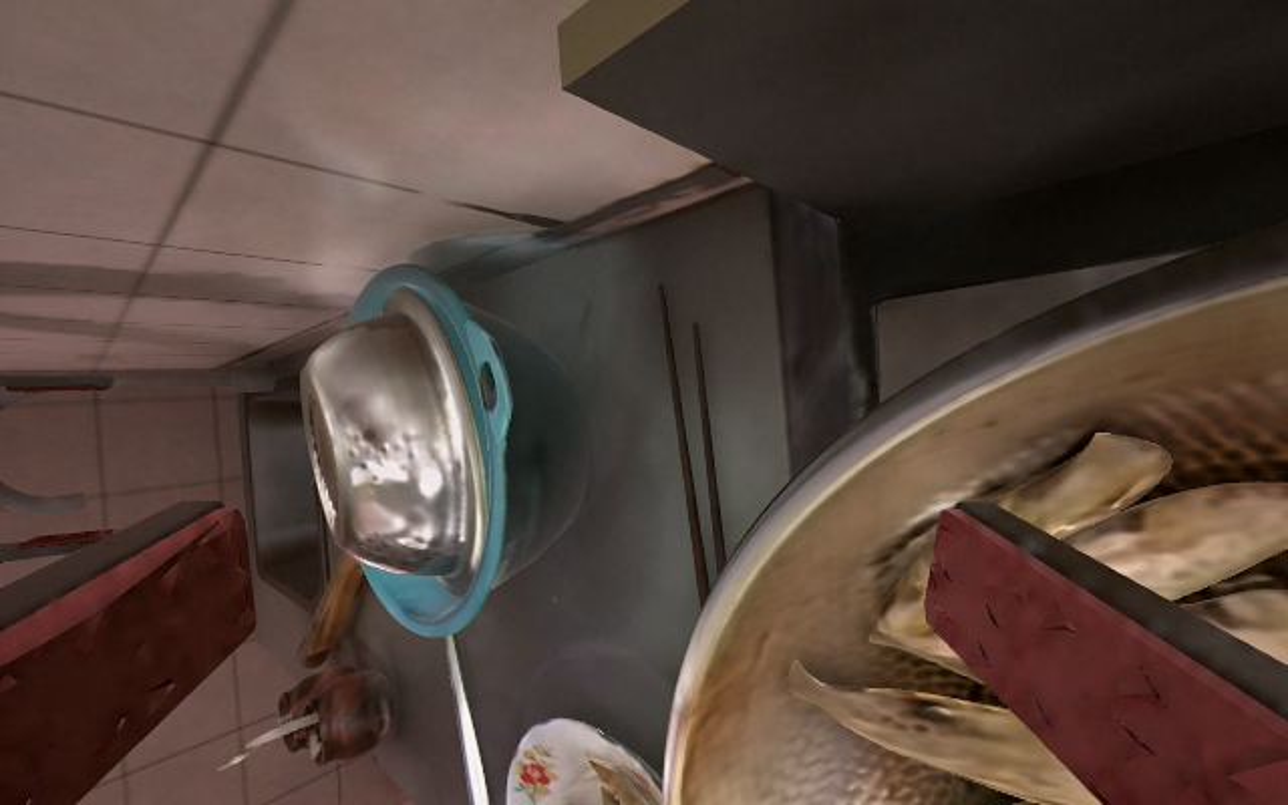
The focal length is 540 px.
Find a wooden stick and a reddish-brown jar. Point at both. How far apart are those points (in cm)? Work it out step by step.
Wooden stick: pixel (349, 574), depth ≈ 59.9 cm
Reddish-brown jar: pixel (353, 731), depth ≈ 55.9 cm
Gap in the image plane ≈ 15.2 cm
Depth gap = 59.9 - 55.9 = 4.0 cm
Straight-line distance = √(gap in the image plane² + depth gap²) = √(15.2² + 4.0²) = 15.7 cm
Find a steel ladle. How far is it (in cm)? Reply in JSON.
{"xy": [469, 753], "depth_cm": 46.7}
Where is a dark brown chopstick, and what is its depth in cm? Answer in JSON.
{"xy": [687, 479], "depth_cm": 29.6}
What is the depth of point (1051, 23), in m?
0.13
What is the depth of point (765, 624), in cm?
17.9
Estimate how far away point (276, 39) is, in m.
0.14
